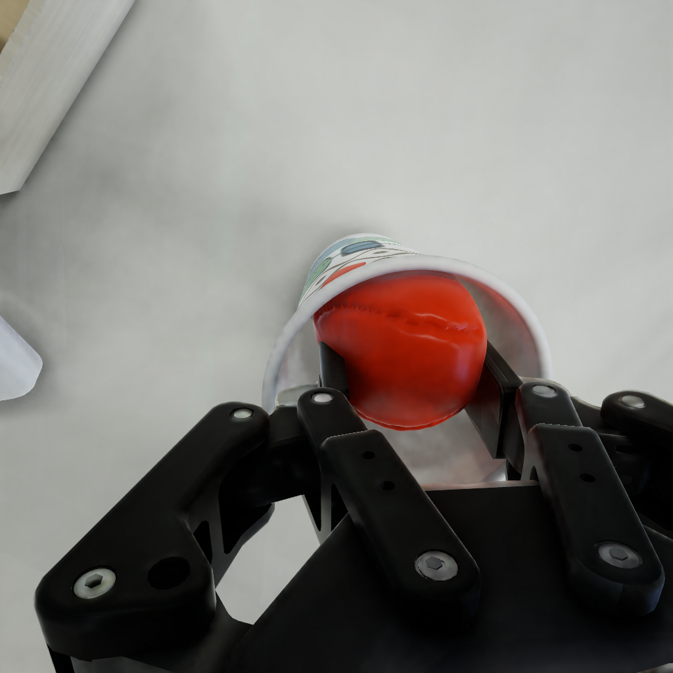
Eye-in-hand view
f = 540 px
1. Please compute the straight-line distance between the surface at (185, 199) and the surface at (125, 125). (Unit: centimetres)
Around 3.9 centimetres.
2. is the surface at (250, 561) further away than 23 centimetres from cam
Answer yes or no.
yes
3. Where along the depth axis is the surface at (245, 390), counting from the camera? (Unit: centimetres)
Roughly 28.4 centimetres from the viewpoint.
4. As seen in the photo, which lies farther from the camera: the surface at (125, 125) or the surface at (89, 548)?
the surface at (125, 125)
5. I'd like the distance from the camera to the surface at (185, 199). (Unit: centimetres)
Roughly 24.7 centimetres from the viewpoint.
